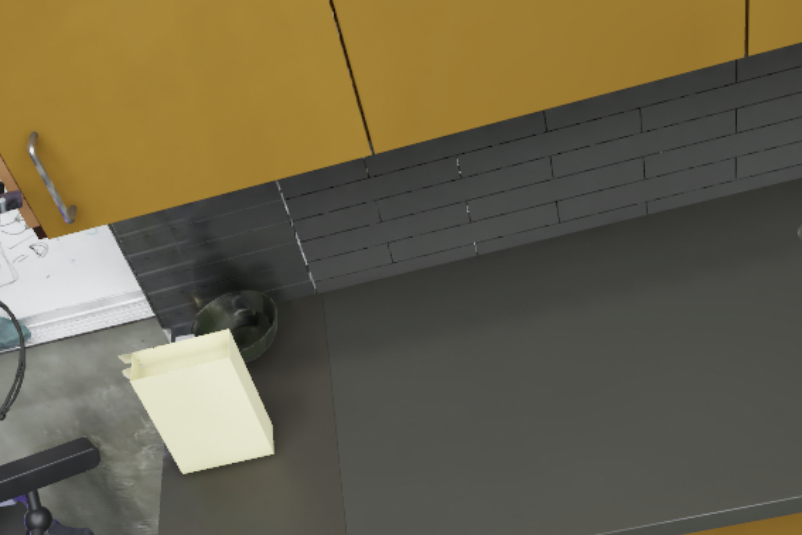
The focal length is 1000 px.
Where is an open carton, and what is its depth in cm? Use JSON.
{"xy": [193, 391], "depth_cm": 153.3}
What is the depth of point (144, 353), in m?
1.562
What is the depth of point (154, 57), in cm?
119.6
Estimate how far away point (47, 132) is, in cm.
126.1
